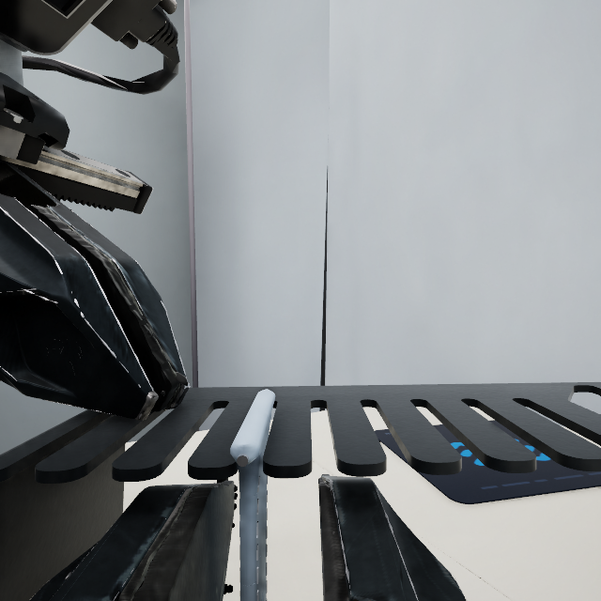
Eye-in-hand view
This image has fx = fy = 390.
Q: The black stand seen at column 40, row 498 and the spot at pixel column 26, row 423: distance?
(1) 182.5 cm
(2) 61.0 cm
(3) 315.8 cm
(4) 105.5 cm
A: (1) 182.5 cm
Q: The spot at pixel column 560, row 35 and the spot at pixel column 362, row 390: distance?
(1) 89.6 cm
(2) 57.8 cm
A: (1) 89.6 cm
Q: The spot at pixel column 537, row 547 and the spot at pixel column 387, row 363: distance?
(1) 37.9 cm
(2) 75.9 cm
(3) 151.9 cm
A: (2) 75.9 cm
